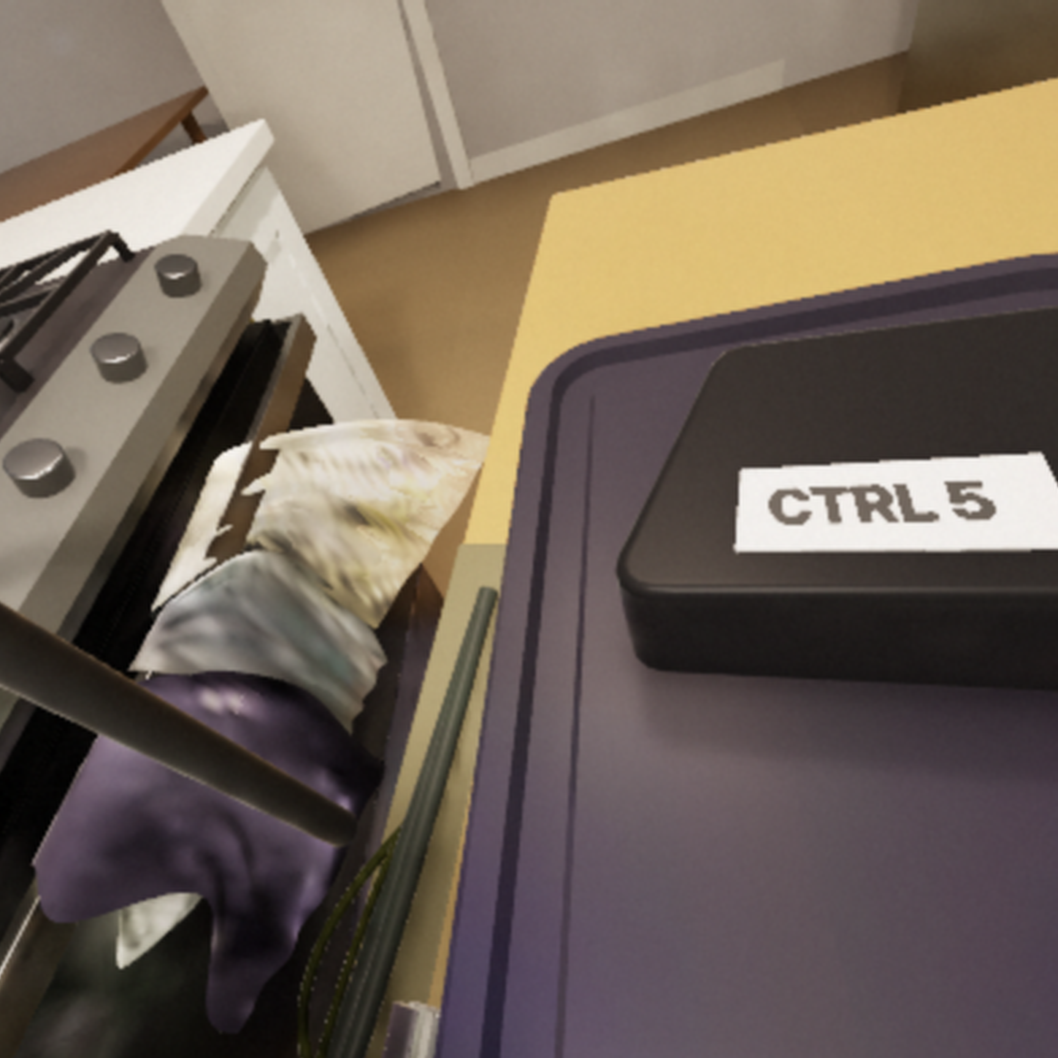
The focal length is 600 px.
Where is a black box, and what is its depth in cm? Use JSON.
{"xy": [951, 466], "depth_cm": 15.0}
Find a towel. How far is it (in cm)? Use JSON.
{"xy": [320, 642], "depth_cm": 67.7}
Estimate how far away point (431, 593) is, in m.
1.22
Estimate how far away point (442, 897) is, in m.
0.36
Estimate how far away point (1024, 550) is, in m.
0.13
